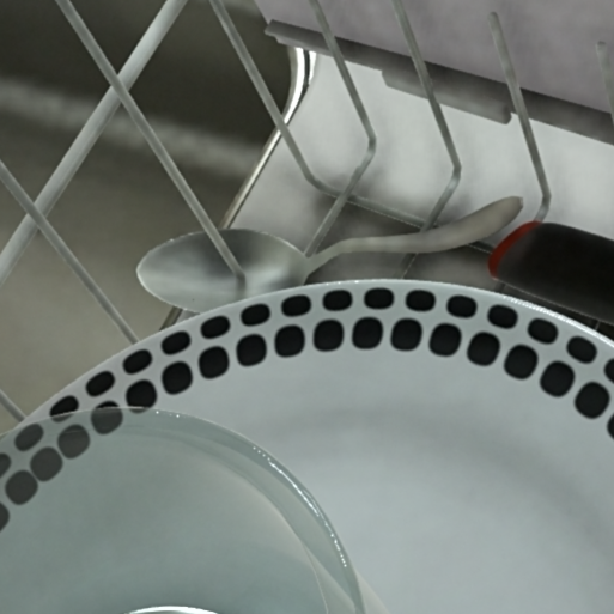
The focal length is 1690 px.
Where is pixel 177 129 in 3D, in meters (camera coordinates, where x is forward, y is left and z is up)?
(0.810, 0.062, 0.084)

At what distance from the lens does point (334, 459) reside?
0.450 m

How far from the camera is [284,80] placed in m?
0.719

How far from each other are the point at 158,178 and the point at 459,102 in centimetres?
29.3

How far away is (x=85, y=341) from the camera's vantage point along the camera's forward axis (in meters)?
0.775

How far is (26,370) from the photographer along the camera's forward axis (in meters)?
0.777

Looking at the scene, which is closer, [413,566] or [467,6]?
[413,566]

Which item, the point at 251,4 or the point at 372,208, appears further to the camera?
the point at 251,4

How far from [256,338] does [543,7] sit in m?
0.125

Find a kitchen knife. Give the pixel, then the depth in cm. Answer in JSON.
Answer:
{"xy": [583, 284], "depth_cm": 52.3}

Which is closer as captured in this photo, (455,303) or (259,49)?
(455,303)

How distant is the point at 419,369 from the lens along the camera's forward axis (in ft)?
1.457

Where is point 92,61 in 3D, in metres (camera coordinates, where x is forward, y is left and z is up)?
(0.795, 0.100, 0.115)

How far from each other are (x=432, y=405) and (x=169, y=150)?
399 millimetres

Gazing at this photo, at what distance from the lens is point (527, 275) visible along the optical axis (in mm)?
533

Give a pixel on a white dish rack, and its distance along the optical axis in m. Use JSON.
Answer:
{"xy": [567, 5], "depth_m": 0.472}

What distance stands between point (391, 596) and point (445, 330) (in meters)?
0.071

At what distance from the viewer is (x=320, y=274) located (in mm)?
586

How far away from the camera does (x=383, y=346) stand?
1.479ft
